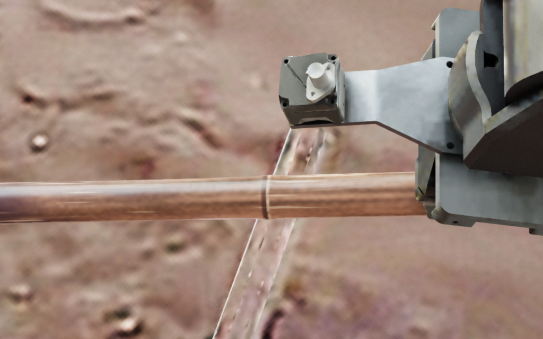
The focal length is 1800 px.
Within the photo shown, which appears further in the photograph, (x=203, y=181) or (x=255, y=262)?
(x=255, y=262)

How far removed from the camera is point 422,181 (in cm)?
81.4

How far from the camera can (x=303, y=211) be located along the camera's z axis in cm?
89.7

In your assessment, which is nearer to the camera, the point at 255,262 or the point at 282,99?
the point at 282,99

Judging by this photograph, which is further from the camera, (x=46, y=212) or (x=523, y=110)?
(x=46, y=212)

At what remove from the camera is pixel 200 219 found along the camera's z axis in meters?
0.910

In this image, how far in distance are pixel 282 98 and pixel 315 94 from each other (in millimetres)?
16

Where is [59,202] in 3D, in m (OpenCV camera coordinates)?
(-0.107, 0.017, 0.912)

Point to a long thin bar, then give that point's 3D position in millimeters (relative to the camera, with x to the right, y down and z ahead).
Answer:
(249, 278), at (-12, 59, 969)

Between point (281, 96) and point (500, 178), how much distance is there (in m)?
0.104

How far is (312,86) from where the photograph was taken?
778 millimetres

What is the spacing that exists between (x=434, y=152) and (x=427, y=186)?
0.63 inches

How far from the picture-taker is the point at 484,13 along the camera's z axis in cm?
76.8

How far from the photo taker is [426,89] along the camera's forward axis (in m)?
0.802

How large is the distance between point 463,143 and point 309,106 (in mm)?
68

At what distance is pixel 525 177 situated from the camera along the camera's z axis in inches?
31.47

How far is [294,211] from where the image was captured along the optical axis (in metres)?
0.898

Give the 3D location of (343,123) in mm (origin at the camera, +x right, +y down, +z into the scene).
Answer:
(32, -20, 794)
